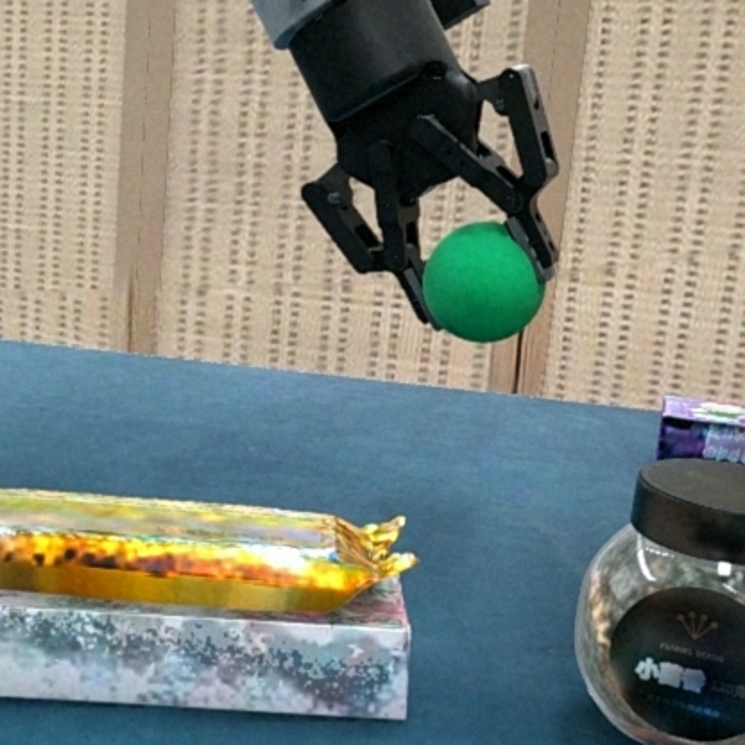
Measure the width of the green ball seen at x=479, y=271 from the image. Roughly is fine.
2 inches

